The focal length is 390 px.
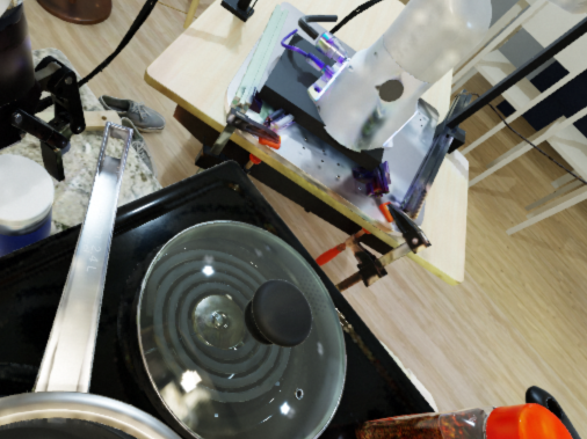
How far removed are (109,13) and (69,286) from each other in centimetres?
209.2

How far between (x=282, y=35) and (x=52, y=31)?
133.5 centimetres

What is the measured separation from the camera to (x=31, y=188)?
28.6cm

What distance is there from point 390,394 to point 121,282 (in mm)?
299

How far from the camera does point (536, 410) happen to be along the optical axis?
11.68 inches

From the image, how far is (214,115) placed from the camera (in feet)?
2.200

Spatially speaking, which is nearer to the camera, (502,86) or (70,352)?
(70,352)

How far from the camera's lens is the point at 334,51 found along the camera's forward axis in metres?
0.746

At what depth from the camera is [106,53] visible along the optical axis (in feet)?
5.584

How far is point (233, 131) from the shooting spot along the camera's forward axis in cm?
66.5

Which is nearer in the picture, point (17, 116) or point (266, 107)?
point (17, 116)

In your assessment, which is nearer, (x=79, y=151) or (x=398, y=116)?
(x=79, y=151)

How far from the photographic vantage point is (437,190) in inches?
36.56

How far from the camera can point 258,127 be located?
0.659 m

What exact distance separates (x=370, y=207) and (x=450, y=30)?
0.908 feet

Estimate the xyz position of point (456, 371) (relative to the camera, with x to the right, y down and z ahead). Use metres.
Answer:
(0.651, 0.688, 1.898)

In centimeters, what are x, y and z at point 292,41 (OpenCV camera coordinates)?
(-2.9, -33.9, 81.4)

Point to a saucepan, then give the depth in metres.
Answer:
(77, 355), 0.176 metres

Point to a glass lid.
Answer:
(214,316)
